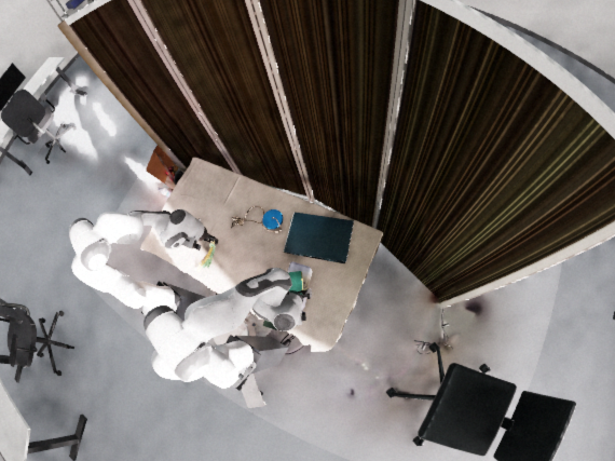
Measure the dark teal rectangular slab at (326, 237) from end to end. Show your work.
Actual size ≈ 30.0 cm
Edges: (288, 231), (349, 242)
Size in the image = √((349 - 288)² + (242 - 231)²) = 62 px
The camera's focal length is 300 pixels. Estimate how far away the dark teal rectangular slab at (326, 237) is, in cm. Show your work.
Depth = focal length × actual size / size in the image = 300 × 30.0 / 62 = 145.2 cm
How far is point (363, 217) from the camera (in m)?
1.96
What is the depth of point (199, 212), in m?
1.55
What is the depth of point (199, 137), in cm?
173.9
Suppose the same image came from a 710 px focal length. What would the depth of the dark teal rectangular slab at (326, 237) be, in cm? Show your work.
Depth = focal length × actual size / size in the image = 710 × 30.0 / 62 = 343.5 cm
